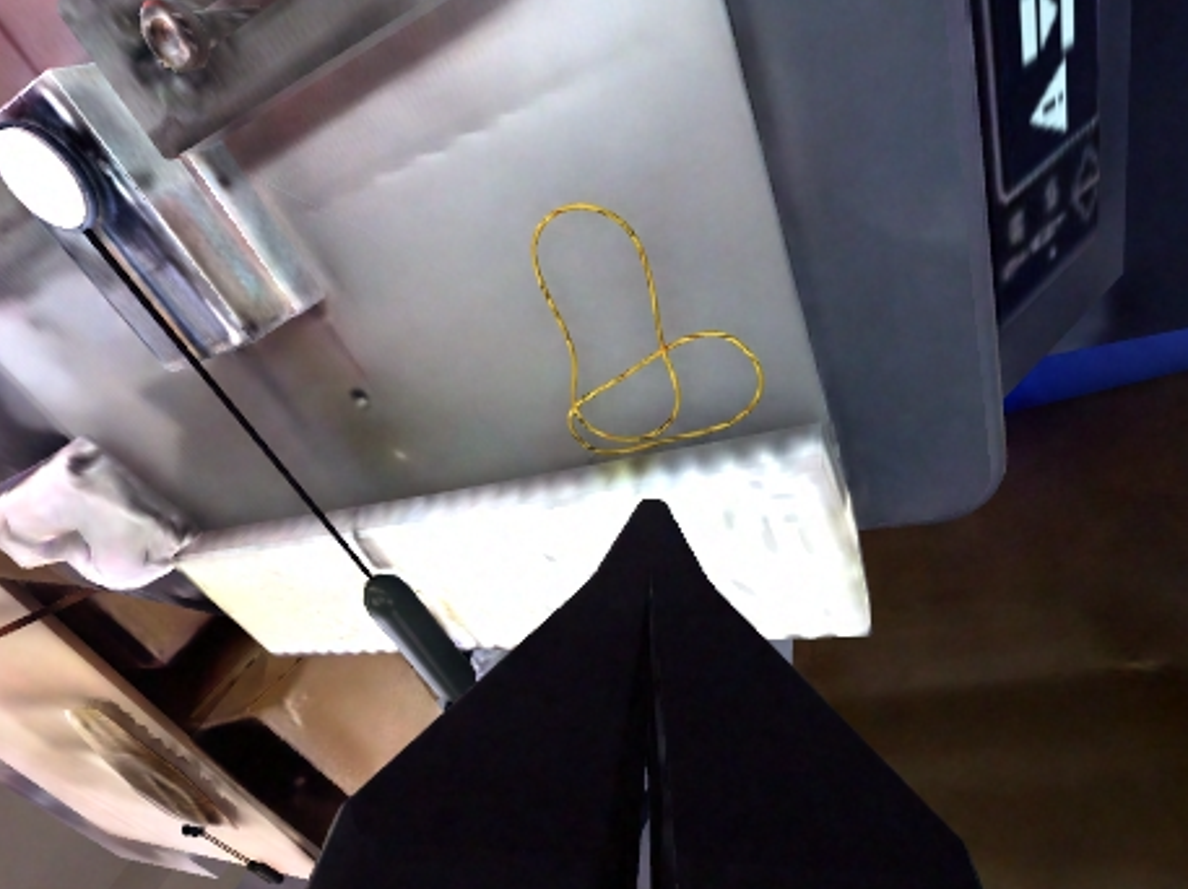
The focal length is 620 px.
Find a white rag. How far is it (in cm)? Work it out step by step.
Position in the image: (105, 518)
Edge pixels: (50, 563), (129, 468)
Span in pixels = sqrt((129 - 50)**2 + (563 - 468)**2) = 124 px
Actual span ~ 5.4 cm
Depth = focal length * actual span / span in pixels = 620 * 5.4 / 124 = 27.0 cm
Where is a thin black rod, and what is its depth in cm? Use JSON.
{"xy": [391, 604], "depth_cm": 23.4}
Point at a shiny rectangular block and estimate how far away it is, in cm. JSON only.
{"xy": [198, 274], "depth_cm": 16.7}
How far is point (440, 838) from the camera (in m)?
0.04
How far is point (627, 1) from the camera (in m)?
0.13
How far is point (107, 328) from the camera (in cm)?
23.3
